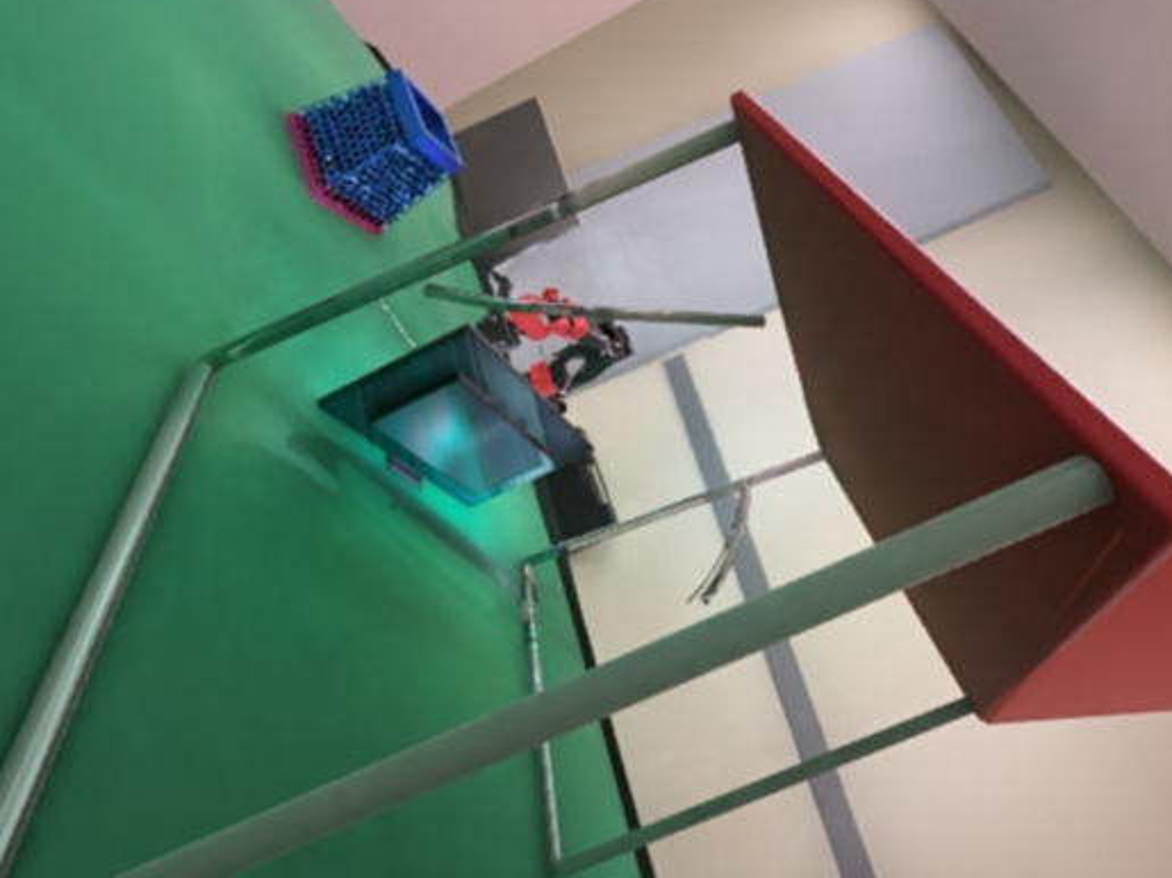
The blue mesh basket at column 362, row 139 and the flat rectangular panel at column 485, row 424 sit about 424 mm from each other.
Edge to edge, the blue mesh basket at column 362, row 139 spans about 204 mm.
The camera sees the blue mesh basket at column 362, row 139 at a depth of 739 mm.
